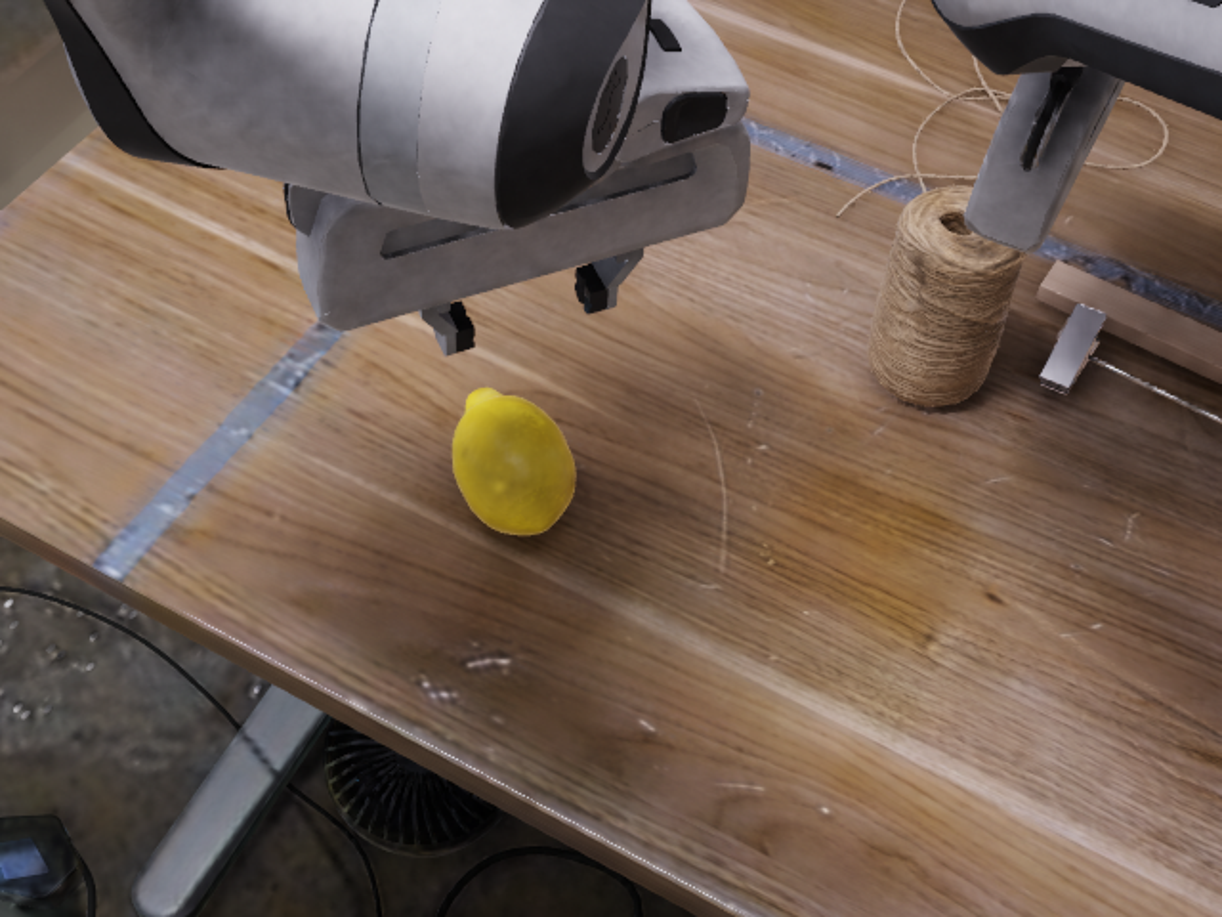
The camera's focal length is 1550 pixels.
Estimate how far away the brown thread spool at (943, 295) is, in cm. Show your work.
Actual size ≈ 6.9 cm
Opposite edges: (882, 277), (1008, 315)
Size in pixels = √((1008 − 882)² + (315 − 277)²) = 132 px
Distance from the camera = focal length × actual size ÷ size in pixels = 1550 × 6.9 ÷ 132 = 81.0 cm
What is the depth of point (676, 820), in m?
0.715
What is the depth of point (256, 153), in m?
0.496
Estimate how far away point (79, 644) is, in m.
1.727
